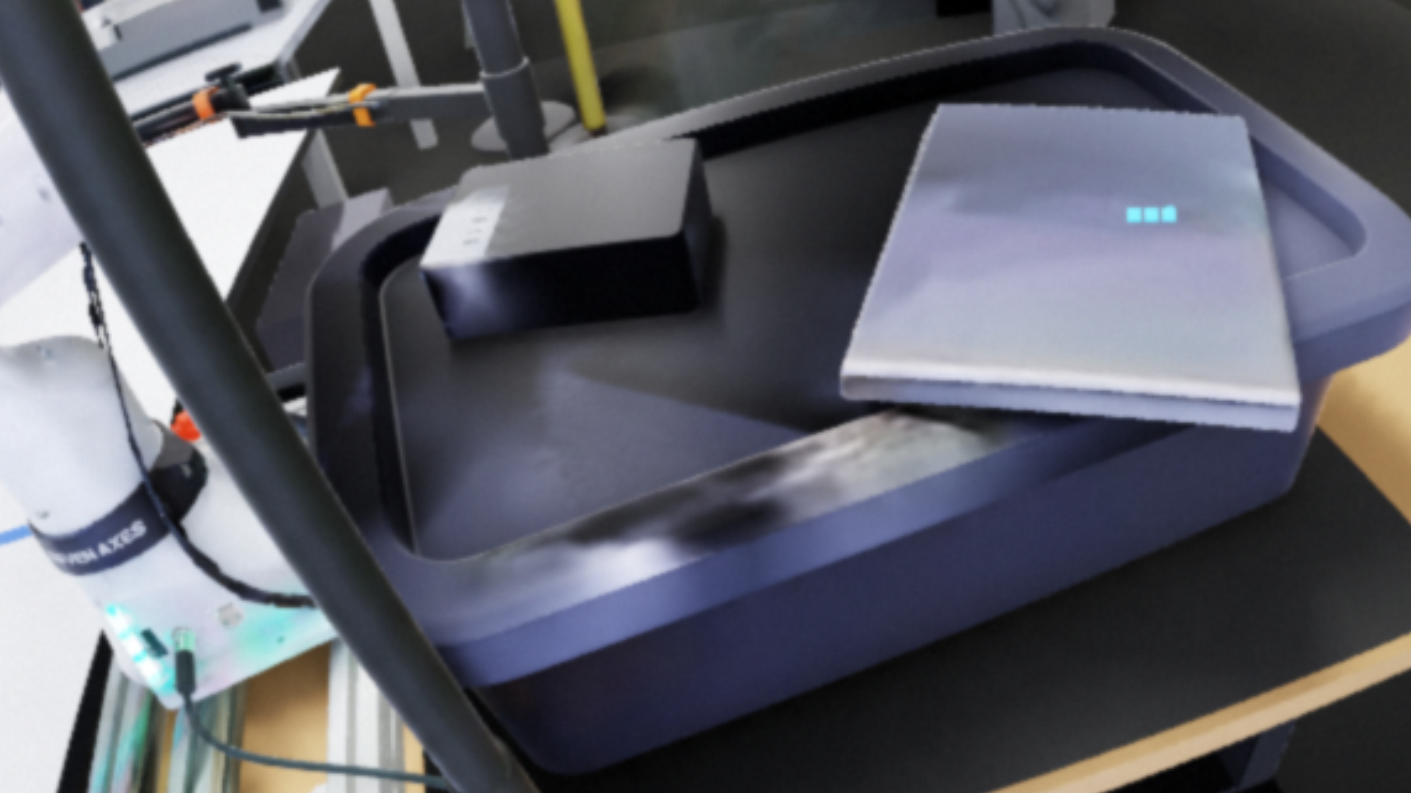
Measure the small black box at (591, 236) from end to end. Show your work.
Real size ~ 16.8 cm
Opposite edges: (422, 258), (708, 222)
Size in the image = sqrt((708 - 422)**2 + (258 - 222)**2) = 288 px
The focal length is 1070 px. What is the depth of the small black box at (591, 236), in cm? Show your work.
Distance from the camera = focal length * real size / size in the image = 1070 * 16.8 / 288 = 62.4 cm
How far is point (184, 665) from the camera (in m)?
0.619
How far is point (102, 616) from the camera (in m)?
0.614
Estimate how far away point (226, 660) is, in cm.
65.9
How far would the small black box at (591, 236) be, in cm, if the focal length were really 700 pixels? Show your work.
Distance from the camera = focal length * real size / size in the image = 700 * 16.8 / 288 = 40.8 cm
